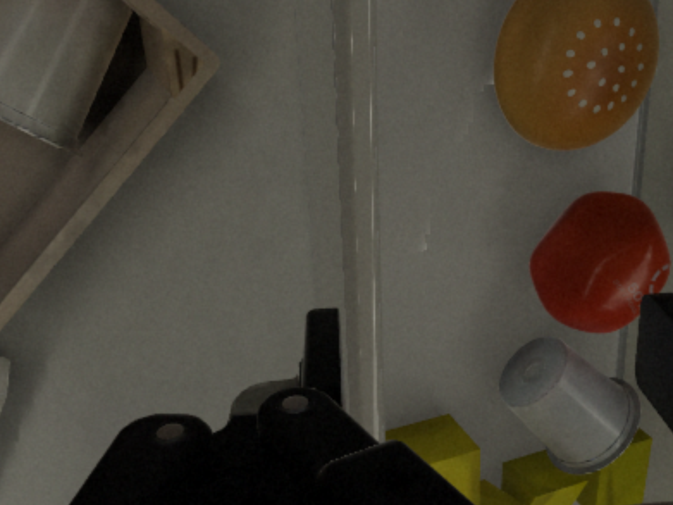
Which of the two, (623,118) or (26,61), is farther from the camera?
(623,118)

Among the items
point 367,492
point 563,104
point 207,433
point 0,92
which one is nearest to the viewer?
point 367,492

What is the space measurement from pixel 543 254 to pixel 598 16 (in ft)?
0.303

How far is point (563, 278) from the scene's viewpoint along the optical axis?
29.8 centimetres

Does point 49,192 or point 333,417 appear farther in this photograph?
point 49,192

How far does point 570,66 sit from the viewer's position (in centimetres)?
27.3

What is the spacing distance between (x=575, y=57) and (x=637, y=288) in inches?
3.66

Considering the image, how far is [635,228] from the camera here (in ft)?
0.960

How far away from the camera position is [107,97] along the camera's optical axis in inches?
9.70

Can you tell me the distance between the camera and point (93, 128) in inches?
9.77

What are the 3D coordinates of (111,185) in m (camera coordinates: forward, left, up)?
(0.199, 0.058, 0.017)

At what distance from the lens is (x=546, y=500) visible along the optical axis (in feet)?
1.137

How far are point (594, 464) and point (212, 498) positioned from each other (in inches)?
10.12

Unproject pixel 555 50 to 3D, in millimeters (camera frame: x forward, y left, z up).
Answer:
(272, -79, 72)

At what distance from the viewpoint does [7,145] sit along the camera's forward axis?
241 mm

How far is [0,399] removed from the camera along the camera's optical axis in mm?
245

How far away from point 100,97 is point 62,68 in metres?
0.043
